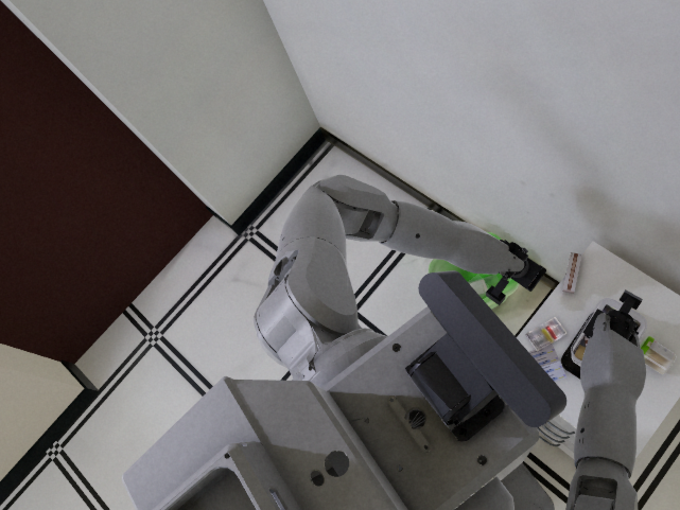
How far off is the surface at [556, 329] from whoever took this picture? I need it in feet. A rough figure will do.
The depth is 5 ft.

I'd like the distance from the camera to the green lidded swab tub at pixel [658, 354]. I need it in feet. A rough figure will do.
Estimated at 5 ft.

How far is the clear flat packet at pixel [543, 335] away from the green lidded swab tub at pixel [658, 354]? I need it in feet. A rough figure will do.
About 1 ft apart.

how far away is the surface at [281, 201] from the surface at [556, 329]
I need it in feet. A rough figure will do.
Straight line: 5 ft.

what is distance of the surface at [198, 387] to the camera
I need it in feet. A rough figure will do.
Around 8 ft.

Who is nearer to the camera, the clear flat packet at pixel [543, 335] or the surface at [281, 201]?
The clear flat packet at pixel [543, 335] is the nearer one.

